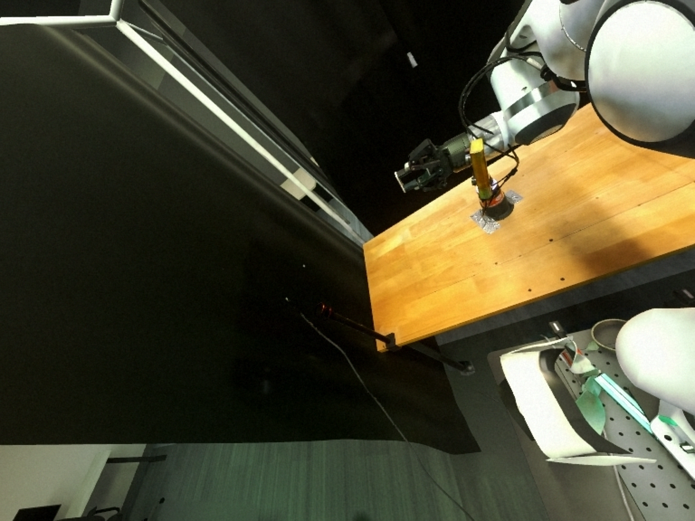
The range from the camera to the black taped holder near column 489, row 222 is 0.88m.
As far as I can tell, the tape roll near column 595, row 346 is 0.55m from the camera.
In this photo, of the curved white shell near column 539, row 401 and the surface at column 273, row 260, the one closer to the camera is the curved white shell near column 539, row 401.
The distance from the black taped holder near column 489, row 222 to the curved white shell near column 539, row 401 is 0.63m.
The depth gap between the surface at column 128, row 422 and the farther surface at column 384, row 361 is 0.67m.
